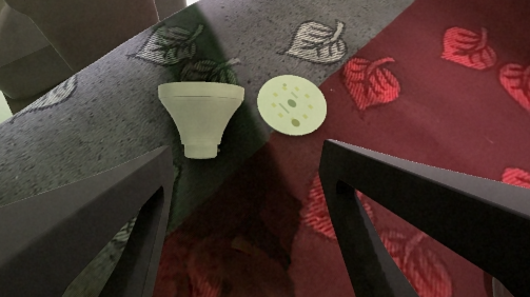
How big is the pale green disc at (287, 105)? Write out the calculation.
Real span ~ 5.6 cm
Opposite edges: (257, 105), (326, 105)
Apparent span = 326 - 257 = 69 px
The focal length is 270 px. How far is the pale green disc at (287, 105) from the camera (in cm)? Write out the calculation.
Depth = focal length * real span / apparent span = 270 * 5.6 / 69 = 21.9 cm
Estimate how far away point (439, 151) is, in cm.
20.2
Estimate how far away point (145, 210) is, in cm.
7.9
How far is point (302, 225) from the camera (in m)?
0.175
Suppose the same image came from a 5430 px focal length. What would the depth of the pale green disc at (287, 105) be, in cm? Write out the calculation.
Depth = focal length * real span / apparent span = 5430 * 5.6 / 69 = 440.7 cm
